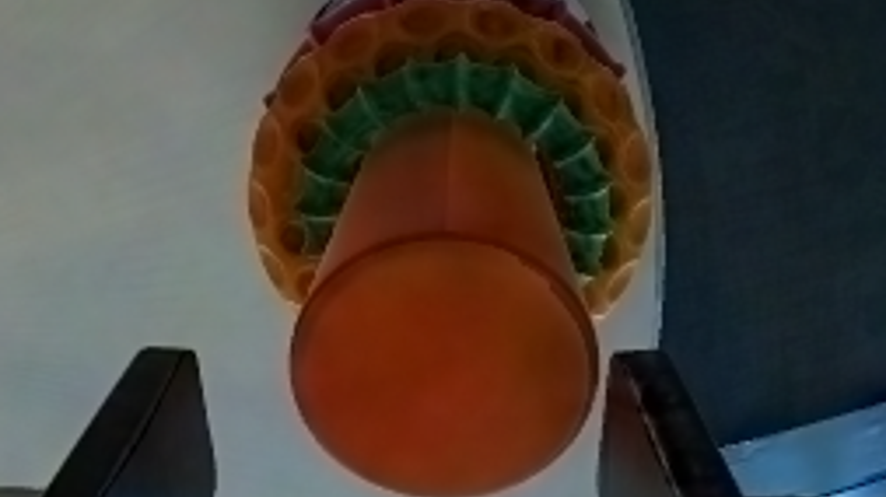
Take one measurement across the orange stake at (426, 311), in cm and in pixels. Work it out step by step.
Actual size ≈ 3.8 cm
Edges: (290, 357), (573, 263)
Apparent size = √((573 - 290)² + (357 - 263)²) = 298 px
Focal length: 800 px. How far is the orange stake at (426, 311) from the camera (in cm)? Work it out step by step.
Depth = focal length · actual size / apparent size = 800 · 3.8 / 298 = 10.2 cm
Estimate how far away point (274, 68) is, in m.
0.28
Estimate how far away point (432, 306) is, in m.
0.10
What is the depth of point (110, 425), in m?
0.07
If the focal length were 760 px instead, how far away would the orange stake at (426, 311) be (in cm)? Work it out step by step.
Depth = focal length · actual size / apparent size = 760 · 3.8 / 298 = 9.7 cm
